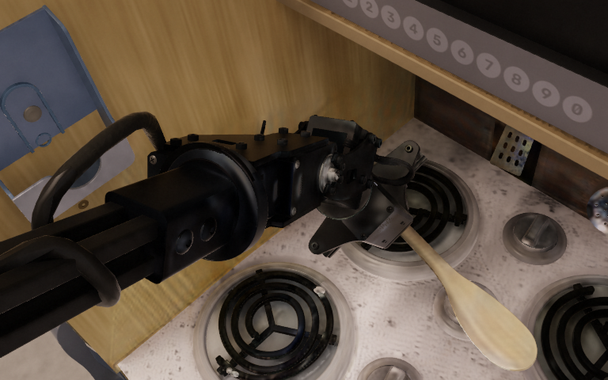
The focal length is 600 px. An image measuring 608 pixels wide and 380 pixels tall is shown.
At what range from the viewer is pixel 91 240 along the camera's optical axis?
0.174m

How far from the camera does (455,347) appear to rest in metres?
0.481

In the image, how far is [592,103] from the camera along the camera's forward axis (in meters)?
0.267

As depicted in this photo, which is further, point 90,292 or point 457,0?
point 457,0

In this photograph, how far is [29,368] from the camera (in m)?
1.179

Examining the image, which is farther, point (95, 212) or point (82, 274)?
point (95, 212)

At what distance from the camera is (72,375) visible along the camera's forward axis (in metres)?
1.159

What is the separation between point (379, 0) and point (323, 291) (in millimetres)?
259

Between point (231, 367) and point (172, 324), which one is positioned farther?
point (172, 324)

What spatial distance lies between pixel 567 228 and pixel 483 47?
30.2cm

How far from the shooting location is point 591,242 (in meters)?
0.525

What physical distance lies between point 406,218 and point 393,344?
0.524 feet

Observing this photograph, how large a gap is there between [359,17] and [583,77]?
139 mm

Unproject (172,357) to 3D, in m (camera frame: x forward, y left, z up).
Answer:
(0.504, 0.111, -0.141)

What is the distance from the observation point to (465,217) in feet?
1.762

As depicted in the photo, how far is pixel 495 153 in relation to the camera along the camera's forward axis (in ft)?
1.782

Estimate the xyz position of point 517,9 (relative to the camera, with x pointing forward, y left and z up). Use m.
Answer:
(0.275, -0.098, 0.083)

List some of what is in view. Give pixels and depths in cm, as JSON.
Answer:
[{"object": "hanging slotted turner", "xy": [495, 161], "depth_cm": 54.5}, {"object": "wooden spatula", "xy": [517, 354], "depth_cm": 36.9}, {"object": "stove knob", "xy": [528, 234], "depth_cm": 51.5}]
